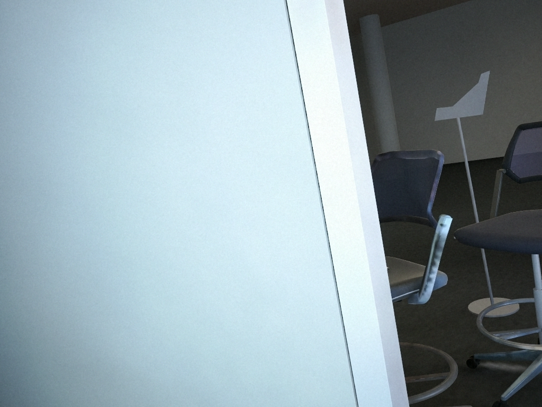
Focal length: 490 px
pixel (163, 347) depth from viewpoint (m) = 1.80
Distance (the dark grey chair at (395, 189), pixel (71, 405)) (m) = 1.72
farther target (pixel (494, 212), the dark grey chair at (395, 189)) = pixel (494, 212)
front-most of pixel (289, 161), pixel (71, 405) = pixel (289, 161)
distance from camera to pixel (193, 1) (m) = 1.41
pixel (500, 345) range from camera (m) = 2.63
